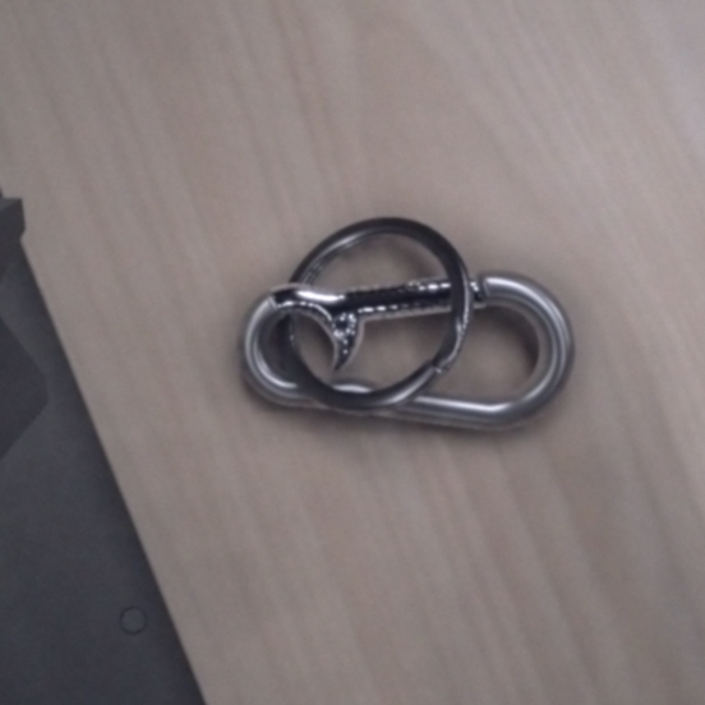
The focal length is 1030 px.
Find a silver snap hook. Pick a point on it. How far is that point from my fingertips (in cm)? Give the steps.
Where the fingertips would meet: pixel (421, 274), depth ≈ 11.1 cm
Silver snap hook: pixel (521, 402), depth ≈ 14.8 cm
Ahead = object depth − fingertip depth = 14.8 − 11.1 = 3.7 cm
Right of the fingertips ≈ 1.5 cm
Down from the fingertips ≈ 1.5 cm
Distance = √(ahead² + right² + down²) = √(3.7² + 1.5² + 1.5²) = 4.3 cm
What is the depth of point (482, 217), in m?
0.156
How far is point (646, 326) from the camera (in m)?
0.154
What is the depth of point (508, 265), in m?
0.155
